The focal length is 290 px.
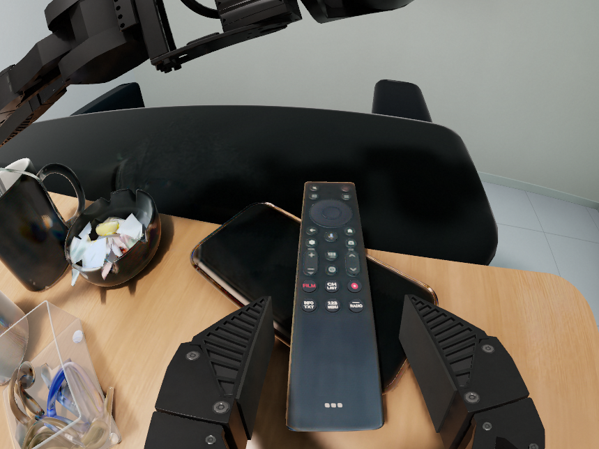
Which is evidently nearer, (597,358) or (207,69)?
(597,358)

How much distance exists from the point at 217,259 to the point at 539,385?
23.7 centimetres

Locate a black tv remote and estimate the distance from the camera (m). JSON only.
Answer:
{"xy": [321, 384], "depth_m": 0.116}

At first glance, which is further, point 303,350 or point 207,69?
point 207,69

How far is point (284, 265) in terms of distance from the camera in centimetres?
18.9

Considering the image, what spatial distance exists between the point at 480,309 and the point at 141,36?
28.8 cm

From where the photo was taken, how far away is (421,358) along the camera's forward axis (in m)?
0.102

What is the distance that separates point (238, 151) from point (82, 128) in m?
0.520

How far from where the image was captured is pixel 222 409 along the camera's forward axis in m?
0.068

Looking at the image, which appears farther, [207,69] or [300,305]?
[207,69]

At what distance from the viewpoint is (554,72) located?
0.896 metres

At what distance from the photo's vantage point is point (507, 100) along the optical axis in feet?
3.680

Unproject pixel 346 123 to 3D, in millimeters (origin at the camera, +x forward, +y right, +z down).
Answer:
(453, 78, -169)

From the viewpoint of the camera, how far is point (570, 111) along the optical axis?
3.230ft

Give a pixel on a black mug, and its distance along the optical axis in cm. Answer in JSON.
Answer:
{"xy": [12, 222], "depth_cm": 14.0}

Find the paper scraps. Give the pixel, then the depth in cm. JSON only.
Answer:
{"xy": [106, 247], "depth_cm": 18.6}

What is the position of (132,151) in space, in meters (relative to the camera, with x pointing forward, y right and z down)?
(0.428, -0.292, -0.123)

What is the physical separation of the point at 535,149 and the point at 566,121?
0.894ft

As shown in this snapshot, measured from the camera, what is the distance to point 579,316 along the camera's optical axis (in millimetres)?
140

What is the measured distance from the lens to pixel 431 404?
85mm
